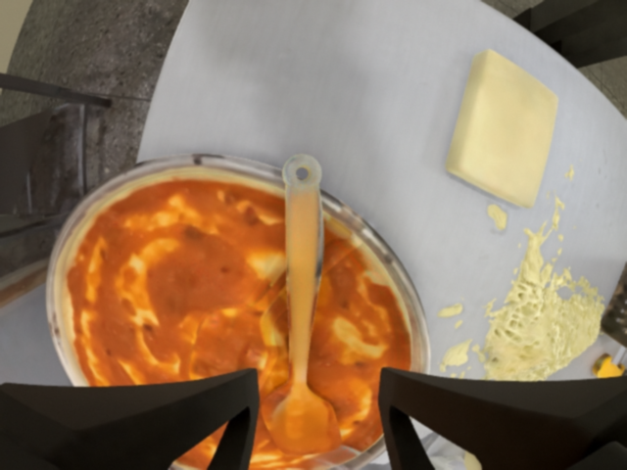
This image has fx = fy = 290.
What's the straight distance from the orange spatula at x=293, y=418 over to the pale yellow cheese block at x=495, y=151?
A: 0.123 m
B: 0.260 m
B
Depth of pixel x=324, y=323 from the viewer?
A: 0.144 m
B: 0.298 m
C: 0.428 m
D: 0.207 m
D
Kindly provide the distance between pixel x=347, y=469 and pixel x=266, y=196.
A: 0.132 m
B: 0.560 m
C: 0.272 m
C
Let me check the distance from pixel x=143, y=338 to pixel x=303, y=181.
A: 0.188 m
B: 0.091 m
A
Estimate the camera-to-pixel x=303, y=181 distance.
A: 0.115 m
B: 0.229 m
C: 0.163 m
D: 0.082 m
C
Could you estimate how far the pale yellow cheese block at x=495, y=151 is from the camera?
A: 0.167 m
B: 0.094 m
A
